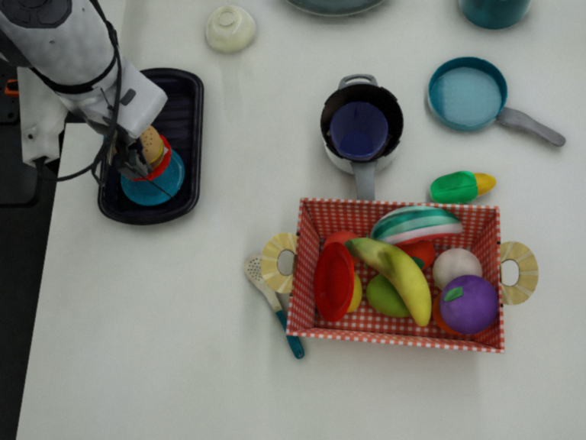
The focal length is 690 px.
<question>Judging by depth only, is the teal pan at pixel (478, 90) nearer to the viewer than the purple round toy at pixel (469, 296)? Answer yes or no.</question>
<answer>No.</answer>
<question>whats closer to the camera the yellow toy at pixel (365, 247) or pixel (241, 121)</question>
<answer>yellow toy at pixel (365, 247)</answer>
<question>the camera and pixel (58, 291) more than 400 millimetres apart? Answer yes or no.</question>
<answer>Yes.</answer>
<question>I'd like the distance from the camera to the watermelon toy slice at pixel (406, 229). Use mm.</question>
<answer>870</answer>
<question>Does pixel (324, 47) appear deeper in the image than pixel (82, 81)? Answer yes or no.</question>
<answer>Yes.</answer>
